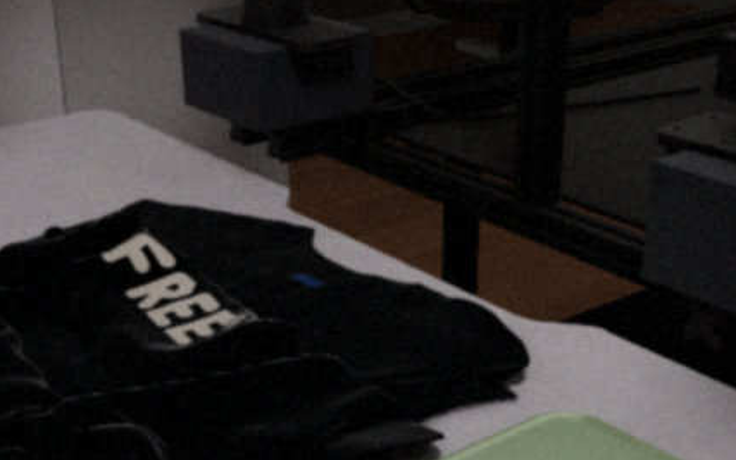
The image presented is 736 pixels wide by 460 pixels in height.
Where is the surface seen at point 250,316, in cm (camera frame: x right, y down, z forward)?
(-8.4, 6.2, 90.4)

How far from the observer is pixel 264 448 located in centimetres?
76.5

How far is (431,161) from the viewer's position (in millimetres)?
1286

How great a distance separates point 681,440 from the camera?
2.648 ft

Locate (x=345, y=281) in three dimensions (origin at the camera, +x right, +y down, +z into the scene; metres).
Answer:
(-0.018, 0.042, 1.037)

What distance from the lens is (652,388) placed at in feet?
2.859

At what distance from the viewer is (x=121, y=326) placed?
92.1 cm

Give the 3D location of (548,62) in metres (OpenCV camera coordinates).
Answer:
(0.154, -0.141, 1.108)

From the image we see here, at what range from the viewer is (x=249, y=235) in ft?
3.735

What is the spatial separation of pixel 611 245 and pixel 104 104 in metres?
0.745

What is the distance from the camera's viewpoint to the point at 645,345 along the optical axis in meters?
1.467

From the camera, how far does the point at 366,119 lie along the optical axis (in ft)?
4.379

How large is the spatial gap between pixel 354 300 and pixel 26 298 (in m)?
0.255

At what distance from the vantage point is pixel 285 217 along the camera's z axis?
3.894ft

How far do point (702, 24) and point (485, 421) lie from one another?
1.055 m
